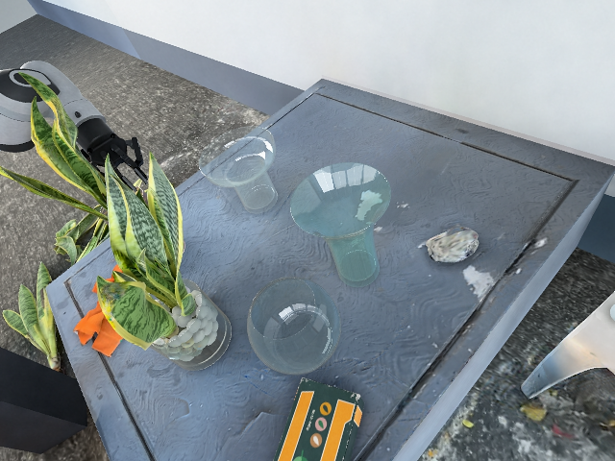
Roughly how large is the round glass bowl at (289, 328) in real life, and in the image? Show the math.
Actual size ≈ 17.0 cm
Edges: (294, 276), (294, 374)
Apparent size = 374 - 276 = 98 px
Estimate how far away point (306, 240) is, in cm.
85.5
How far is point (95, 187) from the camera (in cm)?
76.6
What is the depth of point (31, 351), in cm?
127.0
